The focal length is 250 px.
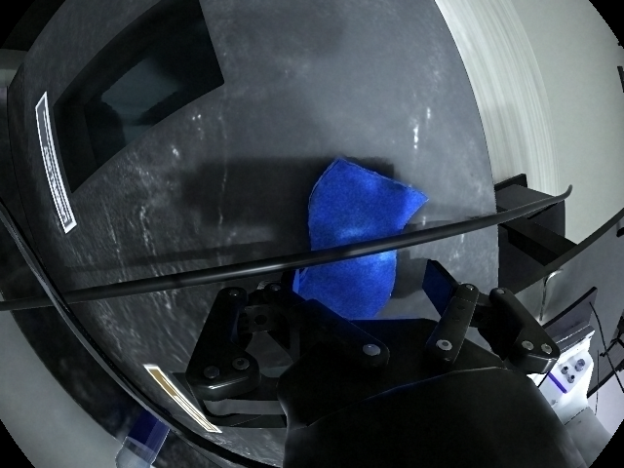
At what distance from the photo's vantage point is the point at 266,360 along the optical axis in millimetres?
241

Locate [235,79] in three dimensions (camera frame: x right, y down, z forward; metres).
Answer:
(-0.057, -0.114, 0.155)

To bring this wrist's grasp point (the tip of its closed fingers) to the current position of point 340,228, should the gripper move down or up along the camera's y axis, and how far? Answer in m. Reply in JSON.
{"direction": "up", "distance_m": 0.025}

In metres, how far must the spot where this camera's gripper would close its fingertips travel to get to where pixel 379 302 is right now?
0.038

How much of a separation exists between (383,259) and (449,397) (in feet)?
0.467

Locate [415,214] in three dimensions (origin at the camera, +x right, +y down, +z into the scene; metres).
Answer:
(0.079, -0.015, 0.180)

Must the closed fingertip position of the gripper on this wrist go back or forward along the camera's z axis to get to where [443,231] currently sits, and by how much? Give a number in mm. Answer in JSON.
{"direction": "back", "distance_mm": 21}

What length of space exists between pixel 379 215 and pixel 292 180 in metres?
0.067

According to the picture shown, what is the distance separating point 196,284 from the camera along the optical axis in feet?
0.413

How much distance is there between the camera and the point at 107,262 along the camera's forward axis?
0.219 metres

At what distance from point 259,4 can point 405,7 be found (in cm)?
11.1

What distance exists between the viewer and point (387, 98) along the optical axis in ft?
0.504

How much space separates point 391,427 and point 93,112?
0.518m

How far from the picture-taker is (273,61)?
0.490 ft

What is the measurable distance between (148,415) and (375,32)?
58.4cm

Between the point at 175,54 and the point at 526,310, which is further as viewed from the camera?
the point at 175,54

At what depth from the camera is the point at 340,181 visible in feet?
0.509

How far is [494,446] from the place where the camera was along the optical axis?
2.0 centimetres

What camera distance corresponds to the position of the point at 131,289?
4.64 inches

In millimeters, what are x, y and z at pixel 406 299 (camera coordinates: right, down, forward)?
(83, 58, 205)

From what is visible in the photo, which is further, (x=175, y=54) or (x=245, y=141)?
(x=175, y=54)

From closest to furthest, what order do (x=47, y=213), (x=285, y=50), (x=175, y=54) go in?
(x=285, y=50) < (x=47, y=213) < (x=175, y=54)

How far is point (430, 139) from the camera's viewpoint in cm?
16.0

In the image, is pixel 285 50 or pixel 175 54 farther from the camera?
pixel 175 54

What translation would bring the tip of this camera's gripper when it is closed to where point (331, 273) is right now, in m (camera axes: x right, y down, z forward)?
(-0.021, 0.007, 0.006)

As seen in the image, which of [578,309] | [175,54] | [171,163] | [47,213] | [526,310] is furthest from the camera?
[578,309]

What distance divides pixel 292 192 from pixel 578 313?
2.272ft
